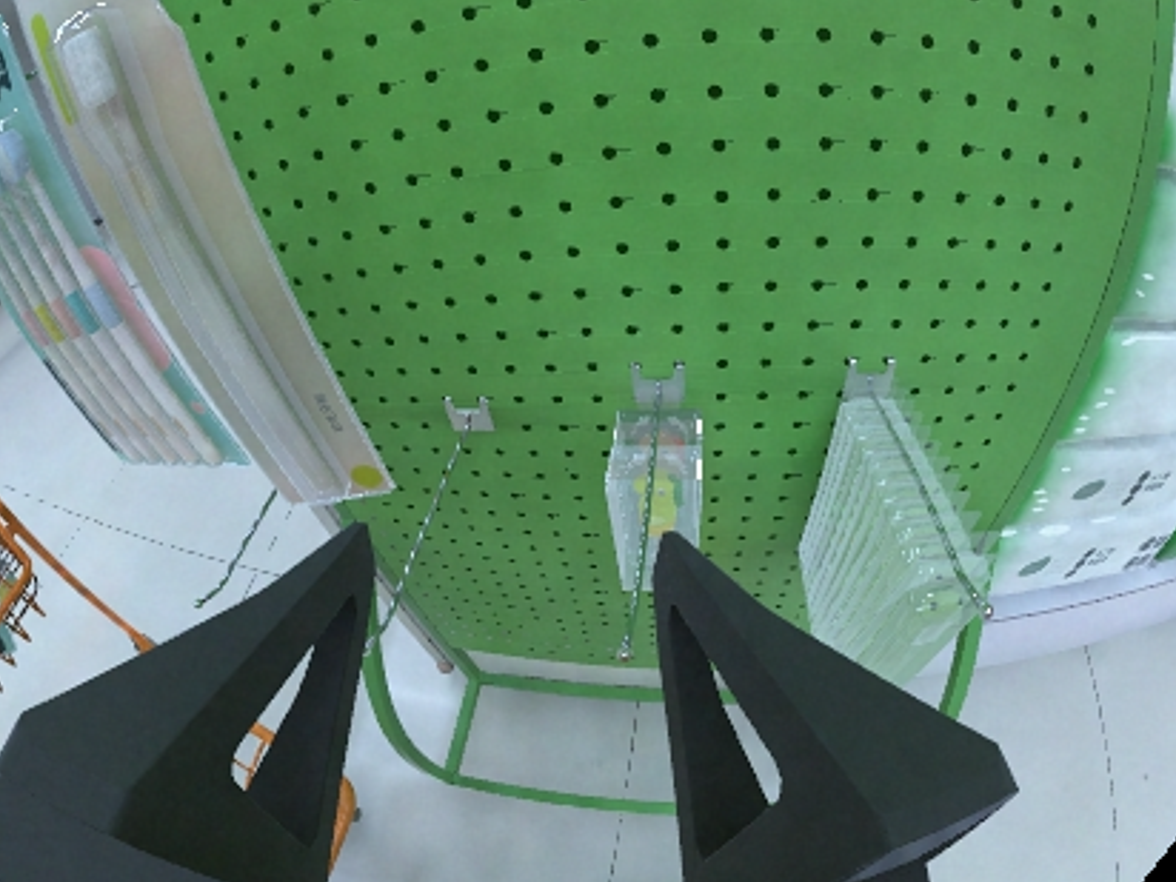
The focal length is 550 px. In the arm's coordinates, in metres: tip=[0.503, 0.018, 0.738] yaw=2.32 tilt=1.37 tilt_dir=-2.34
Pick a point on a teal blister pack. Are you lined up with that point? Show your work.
Teal blister pack: at (158, 412)
Spot straight below the gripper: (635, 823)
Error right in the image ≈ -0.183 m
Error up in the image ≈ 0.098 m
Image right, in the arm's axes = (cos(yaw), sin(yaw)) = (cos(2.32), sin(2.32)) = (-0.681, 0.732)
Image up, in the arm's axes = (-sin(yaw), cos(yaw)) = (-0.732, -0.681)
Move = error right × image right + error up × image up = -0.183 × (-0.681, 0.732) + 0.098 × (-0.732, -0.681) = (0.053, -0.201) m
Goal = tip + move = (0.503, 0.018) + (0.053, -0.201) = (0.556, -0.183) m
Length of the move = √(0.053² + (-0.201)²) = 0.208 m
Lined up (within 0.02 m)? 0.208 ≥ 0.02, so no
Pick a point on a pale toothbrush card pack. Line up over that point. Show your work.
Pale toothbrush card pack: at (175, 149)
Spot straight below the gripper: (635, 823)
Error right in the image ≈ -0.086 m
Error up in the image ≈ 0.079 m
Image right, in the arm's axes = (cos(yaw), sin(yaw)) = (cos(2.32), sin(2.32)) = (-0.681, 0.732)
Image up, in the arm's axes = (-sin(yaw), cos(yaw)) = (-0.732, -0.681)
Move = error right × image right + error up × image up = -0.086 × (-0.681, 0.732) + 0.079 × (-0.732, -0.681) = (0.001, -0.117) m
Goal = tip + move = (0.503, 0.018) + (0.001, -0.117) = (0.504, -0.099) m
Length of the move = √(0.001² + (-0.117)²) = 0.117 m
Lined up before the move (within 0.02 m)? 0.117 ≥ 0.02, so no
